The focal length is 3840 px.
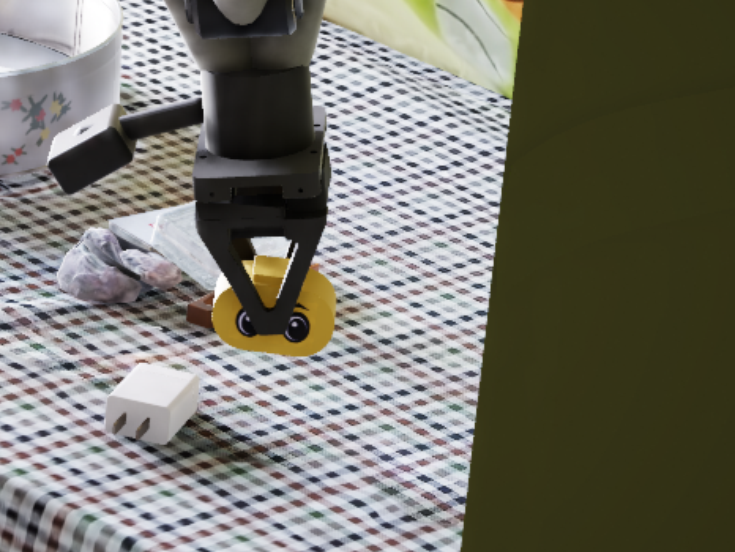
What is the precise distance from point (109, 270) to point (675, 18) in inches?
34.61

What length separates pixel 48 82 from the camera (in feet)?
7.551

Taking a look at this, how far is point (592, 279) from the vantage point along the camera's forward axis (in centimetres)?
133.9

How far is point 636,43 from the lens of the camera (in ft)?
4.288

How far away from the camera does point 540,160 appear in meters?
1.277

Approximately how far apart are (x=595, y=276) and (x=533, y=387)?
0.147 feet

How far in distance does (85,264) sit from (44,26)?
37.9cm

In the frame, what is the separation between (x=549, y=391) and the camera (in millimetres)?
1342

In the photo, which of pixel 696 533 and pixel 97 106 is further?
pixel 97 106

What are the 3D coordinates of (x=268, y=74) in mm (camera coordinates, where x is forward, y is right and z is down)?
(1950, -50, -102)

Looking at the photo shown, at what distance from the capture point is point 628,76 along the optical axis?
1311mm

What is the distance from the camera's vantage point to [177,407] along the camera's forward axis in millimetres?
2004

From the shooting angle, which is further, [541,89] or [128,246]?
[128,246]

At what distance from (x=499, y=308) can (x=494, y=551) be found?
0.103m

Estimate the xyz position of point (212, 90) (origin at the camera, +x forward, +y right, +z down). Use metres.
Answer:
(1.962, -0.079, -0.095)

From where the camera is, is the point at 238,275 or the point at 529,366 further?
the point at 238,275

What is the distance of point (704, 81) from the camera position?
1337 millimetres
